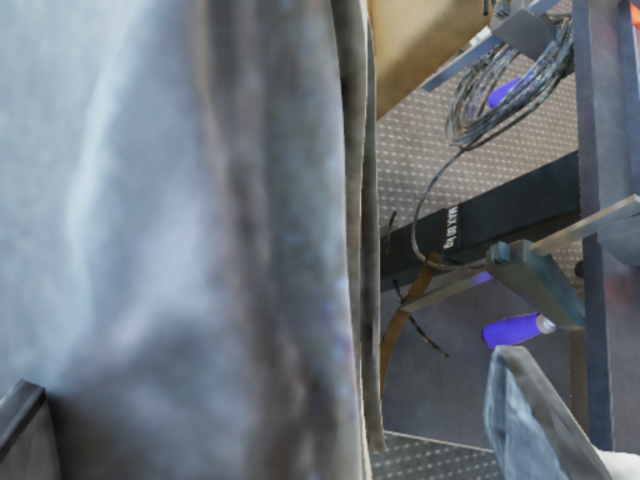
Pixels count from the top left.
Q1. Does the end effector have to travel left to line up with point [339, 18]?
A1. nope

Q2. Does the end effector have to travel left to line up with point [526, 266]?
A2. nope

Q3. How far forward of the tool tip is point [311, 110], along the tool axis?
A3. 2.2 cm

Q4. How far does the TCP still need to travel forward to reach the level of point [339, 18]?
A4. 6.8 cm

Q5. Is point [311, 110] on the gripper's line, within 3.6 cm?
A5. nope

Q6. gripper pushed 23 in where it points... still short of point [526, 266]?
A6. nope

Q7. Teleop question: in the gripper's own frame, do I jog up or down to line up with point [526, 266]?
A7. down

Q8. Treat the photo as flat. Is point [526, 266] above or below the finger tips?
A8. above

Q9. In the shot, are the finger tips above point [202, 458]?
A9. yep

